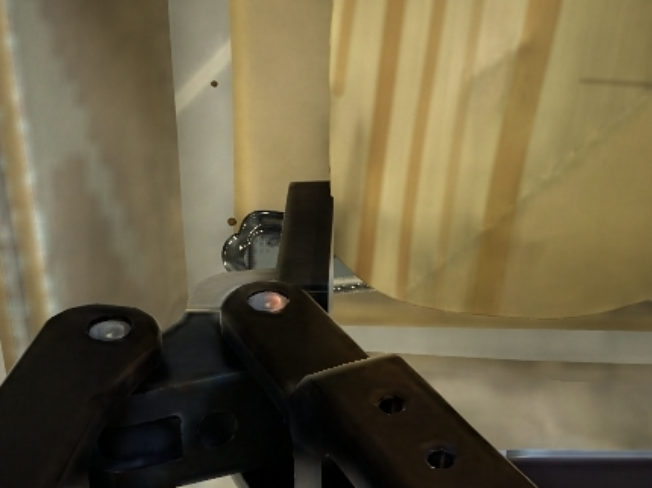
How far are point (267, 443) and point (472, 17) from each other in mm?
66

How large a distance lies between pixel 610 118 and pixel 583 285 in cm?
2.8

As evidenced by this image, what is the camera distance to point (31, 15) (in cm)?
16.0

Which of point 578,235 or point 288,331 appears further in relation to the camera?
point 578,235

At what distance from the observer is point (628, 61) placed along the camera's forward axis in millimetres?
143

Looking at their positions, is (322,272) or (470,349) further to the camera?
(470,349)

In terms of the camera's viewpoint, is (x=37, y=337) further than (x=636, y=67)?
No

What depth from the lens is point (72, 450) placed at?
9.6 cm

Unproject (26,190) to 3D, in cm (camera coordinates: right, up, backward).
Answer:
(-5.0, 0.9, -16.8)

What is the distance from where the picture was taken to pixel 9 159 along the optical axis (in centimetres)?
16.5

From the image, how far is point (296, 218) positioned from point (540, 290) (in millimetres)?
43

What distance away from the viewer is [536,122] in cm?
14.7

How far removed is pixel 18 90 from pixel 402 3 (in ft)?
0.210

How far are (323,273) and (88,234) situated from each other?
2.74 inches

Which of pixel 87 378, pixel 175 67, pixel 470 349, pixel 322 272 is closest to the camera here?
pixel 87 378

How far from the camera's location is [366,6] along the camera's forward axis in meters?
0.140

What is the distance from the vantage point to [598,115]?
0.481 ft

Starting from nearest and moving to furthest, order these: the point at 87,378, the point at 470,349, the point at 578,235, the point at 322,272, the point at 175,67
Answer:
1. the point at 87,378
2. the point at 322,272
3. the point at 578,235
4. the point at 175,67
5. the point at 470,349

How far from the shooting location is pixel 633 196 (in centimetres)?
15.2

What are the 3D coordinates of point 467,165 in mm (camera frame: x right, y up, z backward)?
(21, 12, -150)

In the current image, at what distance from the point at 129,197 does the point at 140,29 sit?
0.032 metres

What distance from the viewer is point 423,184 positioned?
152mm

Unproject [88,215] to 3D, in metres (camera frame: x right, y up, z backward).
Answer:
(-0.044, 0.005, -0.184)
